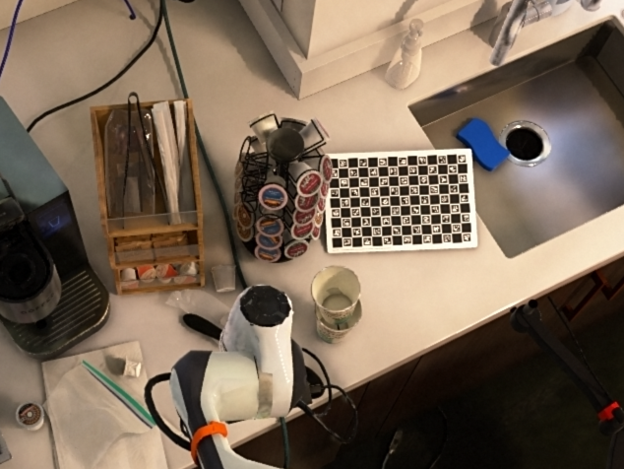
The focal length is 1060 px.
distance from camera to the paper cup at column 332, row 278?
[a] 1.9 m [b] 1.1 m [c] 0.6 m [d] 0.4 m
[a]

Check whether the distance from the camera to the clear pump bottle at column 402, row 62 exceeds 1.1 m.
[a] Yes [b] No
[a]

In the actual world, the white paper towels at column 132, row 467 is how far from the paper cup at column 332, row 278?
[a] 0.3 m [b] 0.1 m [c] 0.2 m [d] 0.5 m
[d]

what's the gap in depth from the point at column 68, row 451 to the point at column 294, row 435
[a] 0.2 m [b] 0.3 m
[b]

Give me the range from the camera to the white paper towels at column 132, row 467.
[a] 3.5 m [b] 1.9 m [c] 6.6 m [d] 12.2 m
[b]

